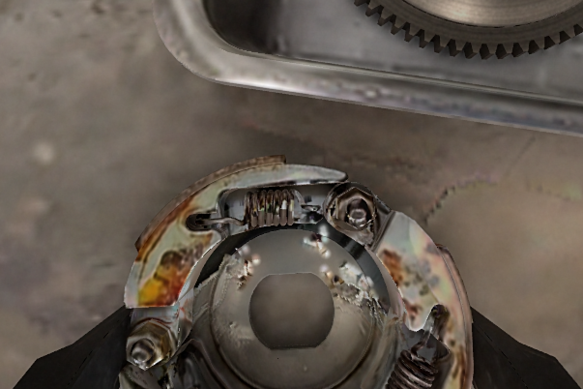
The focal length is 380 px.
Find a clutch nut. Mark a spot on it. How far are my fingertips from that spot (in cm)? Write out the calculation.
Where the fingertips would meet: pixel (295, 281), depth ≈ 13.2 cm
Clutch nut: pixel (343, 205), depth ≈ 10.3 cm
Ahead = object depth − fingertip depth = 10.3 − 13.2 = -2.9 cm
Right of the fingertips ≈ 1.3 cm
Down from the fingertips ≈ -3.0 cm
Distance = √(ahead² + right² + down²) = √((-2.9)² + 1.3² + (-3.0)²) = 4.4 cm
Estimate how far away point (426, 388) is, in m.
0.103
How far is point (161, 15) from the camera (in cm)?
9.6
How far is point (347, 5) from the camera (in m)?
0.137
